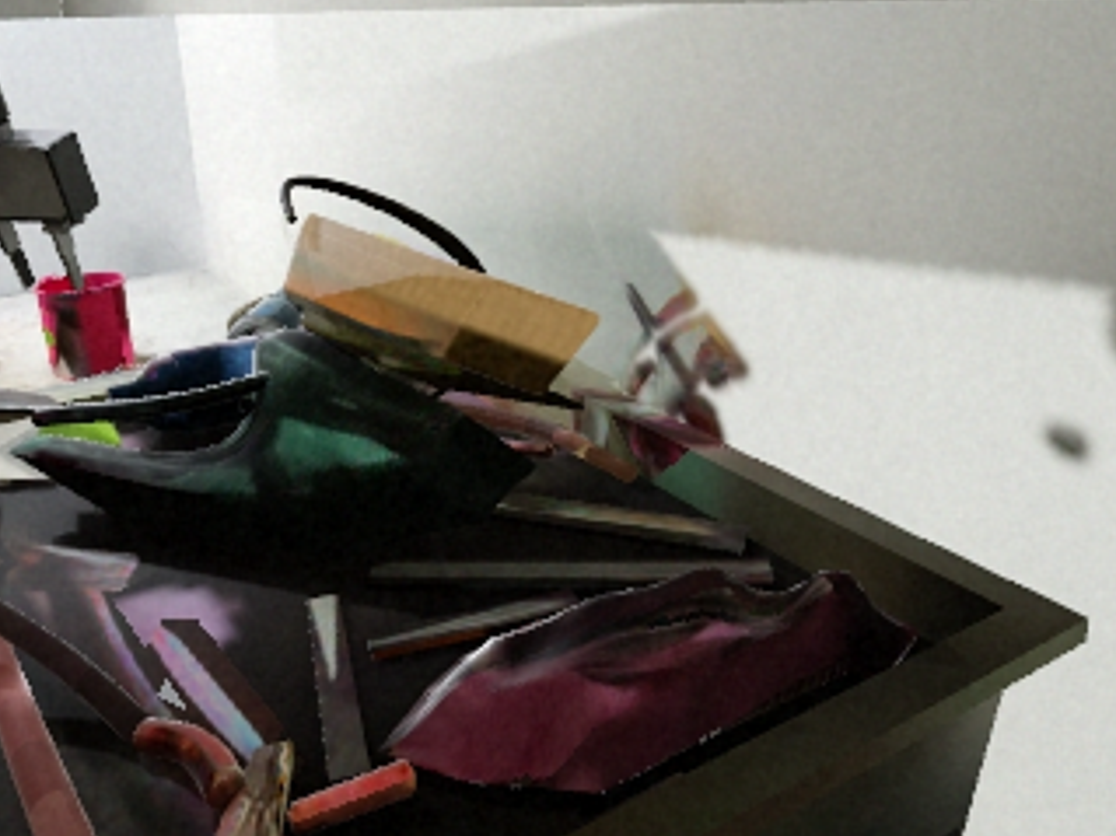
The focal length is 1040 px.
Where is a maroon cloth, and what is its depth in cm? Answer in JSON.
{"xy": [718, 648], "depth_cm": 44.2}
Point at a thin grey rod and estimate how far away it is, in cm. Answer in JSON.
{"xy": [477, 571], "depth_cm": 54.6}
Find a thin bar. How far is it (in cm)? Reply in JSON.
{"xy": [729, 536], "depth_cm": 57.6}
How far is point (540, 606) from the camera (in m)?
0.514
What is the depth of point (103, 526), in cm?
61.9
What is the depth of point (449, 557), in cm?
57.2
